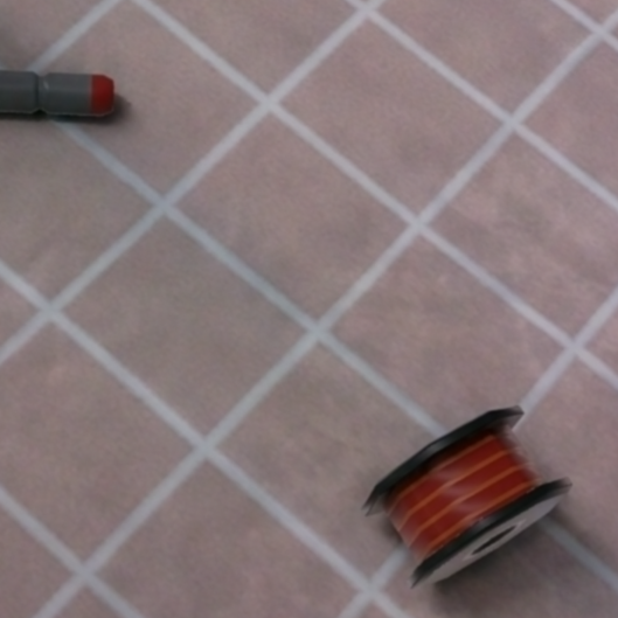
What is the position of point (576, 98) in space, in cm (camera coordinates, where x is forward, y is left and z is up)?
(42.1, -6.9, 5.4)

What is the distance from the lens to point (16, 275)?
0.376 m

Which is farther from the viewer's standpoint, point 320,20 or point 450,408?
point 320,20

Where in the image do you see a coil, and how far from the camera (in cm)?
(434, 490), 33.8 cm

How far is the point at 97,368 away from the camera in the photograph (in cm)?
37.0

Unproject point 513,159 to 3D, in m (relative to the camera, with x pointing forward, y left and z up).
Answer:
(0.411, -0.051, 0.037)

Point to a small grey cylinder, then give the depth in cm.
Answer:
[35, 90], 38.6 cm

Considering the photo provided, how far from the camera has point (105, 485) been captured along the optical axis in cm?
35.9

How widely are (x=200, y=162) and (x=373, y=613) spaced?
117 mm

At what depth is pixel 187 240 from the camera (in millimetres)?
387

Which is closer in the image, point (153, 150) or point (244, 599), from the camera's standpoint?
point (244, 599)

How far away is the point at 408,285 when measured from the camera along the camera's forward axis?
15.42 inches

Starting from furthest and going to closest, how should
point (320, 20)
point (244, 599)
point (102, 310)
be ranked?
point (320, 20) → point (102, 310) → point (244, 599)

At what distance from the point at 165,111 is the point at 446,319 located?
8.6 cm

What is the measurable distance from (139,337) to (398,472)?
0.074 meters

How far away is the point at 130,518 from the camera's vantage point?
0.357m

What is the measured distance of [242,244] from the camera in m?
0.389

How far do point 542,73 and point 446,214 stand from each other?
0.050 m

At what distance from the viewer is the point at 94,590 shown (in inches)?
13.73
